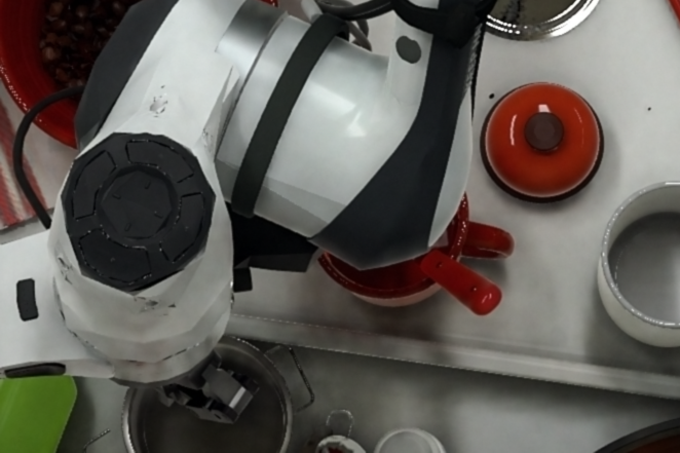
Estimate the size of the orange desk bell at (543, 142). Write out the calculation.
Actual span ~ 7.1 cm
Endpoints: (479, 142), (603, 142)
Span in the image = 603 - 479 = 124 px
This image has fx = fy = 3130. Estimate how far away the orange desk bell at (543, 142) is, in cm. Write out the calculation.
Depth = focal length * actual span / span in the image = 3130 * 7.1 / 124 = 179.2 cm
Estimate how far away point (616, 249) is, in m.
1.792
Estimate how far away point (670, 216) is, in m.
1.795
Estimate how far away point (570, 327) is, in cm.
179.0
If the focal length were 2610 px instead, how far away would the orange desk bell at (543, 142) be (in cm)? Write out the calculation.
Depth = focal length * actual span / span in the image = 2610 * 7.1 / 124 = 149.4 cm
